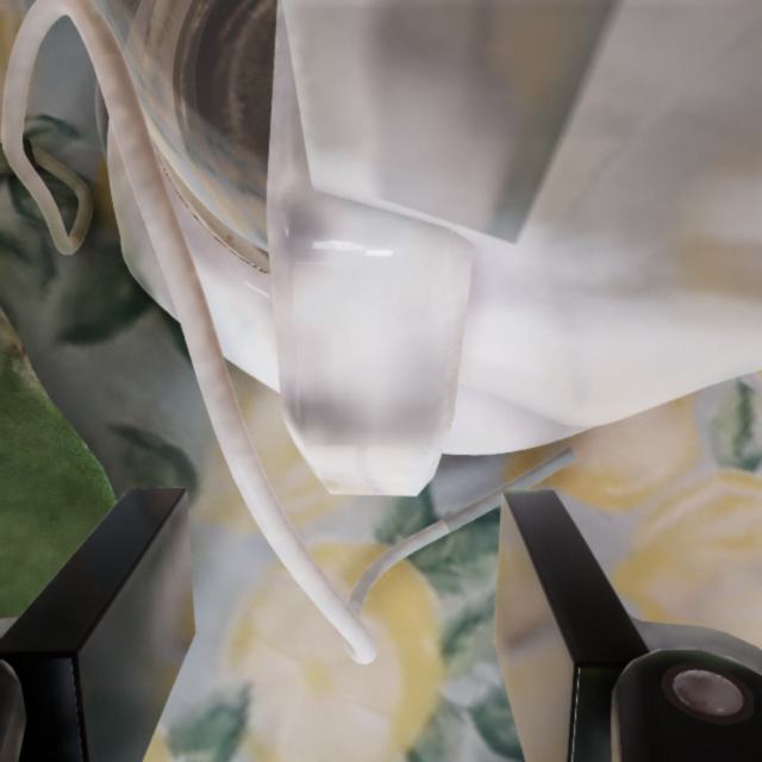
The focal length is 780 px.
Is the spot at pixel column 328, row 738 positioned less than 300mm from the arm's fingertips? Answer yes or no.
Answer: Yes
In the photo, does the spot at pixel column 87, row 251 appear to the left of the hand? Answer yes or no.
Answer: Yes
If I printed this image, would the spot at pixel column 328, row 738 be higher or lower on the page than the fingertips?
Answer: Lower
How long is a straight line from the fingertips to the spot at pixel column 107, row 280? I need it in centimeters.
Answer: 21.6cm
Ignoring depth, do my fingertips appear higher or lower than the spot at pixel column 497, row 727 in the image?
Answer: Higher
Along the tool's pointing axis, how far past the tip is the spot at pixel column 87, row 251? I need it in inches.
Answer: 7.8in
